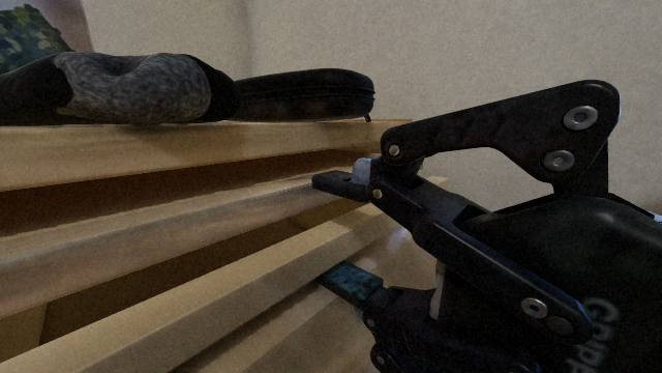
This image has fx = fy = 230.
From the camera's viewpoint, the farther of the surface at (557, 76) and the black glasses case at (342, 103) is the surface at (557, 76).
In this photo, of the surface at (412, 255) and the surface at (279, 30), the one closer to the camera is the surface at (412, 255).
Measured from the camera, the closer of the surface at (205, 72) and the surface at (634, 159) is the surface at (205, 72).
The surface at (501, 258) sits 2.6 inches from the camera.
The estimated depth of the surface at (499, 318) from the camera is 2.9 inches.
